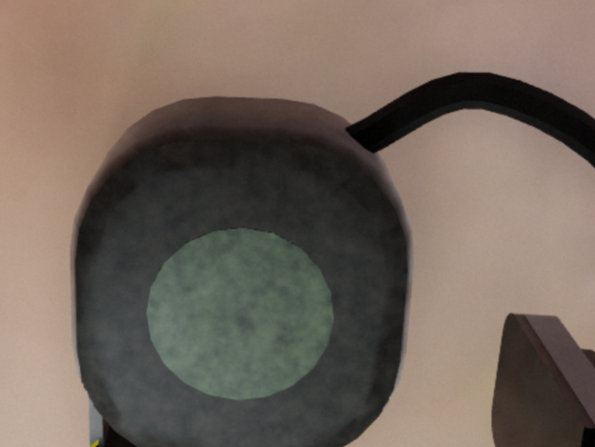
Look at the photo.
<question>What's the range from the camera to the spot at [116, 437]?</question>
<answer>180 mm.</answer>
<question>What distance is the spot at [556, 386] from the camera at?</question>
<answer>126 mm.</answer>
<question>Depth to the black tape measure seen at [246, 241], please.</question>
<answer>152 mm.</answer>
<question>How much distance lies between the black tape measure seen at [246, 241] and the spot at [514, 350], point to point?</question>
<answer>43 mm.</answer>
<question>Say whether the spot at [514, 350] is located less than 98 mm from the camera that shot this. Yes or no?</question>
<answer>No.</answer>
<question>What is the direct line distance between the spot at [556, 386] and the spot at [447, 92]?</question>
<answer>51 mm.</answer>
